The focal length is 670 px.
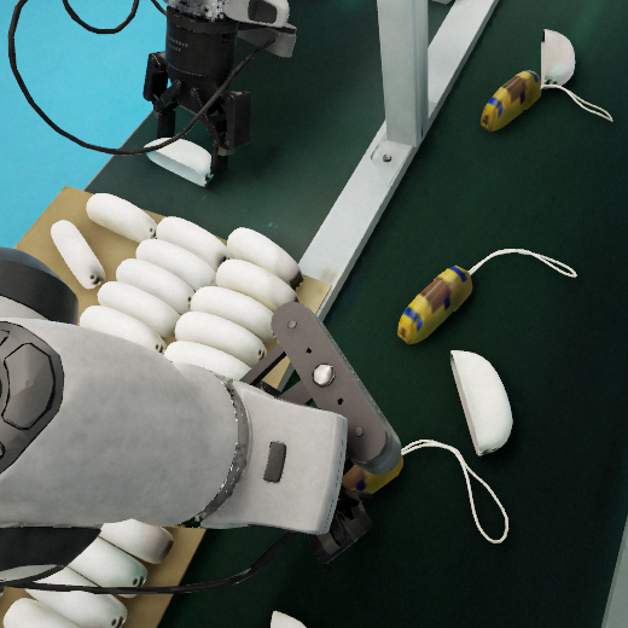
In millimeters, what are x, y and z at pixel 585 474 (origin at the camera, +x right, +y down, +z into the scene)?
(228, 133, 572)

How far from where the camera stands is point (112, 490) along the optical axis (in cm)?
29.5

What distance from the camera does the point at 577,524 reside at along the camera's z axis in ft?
1.813

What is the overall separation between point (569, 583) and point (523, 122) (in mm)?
510

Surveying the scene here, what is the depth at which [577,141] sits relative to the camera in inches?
29.97

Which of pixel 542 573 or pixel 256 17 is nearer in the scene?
pixel 542 573

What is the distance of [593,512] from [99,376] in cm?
43.9

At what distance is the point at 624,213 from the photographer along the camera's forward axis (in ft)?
2.302

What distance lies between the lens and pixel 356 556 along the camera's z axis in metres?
0.563

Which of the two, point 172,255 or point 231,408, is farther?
point 172,255

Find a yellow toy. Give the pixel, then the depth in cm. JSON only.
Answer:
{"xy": [449, 288], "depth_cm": 63.8}

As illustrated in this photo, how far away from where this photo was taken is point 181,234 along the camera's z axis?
2.267ft

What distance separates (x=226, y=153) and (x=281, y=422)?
44.6 cm

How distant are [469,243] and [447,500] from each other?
0.272 meters

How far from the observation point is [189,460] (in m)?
0.331

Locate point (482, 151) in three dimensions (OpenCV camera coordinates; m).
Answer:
(0.198, -0.191, 0.773)

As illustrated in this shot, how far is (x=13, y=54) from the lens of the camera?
1.863ft

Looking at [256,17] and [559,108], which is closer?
[256,17]
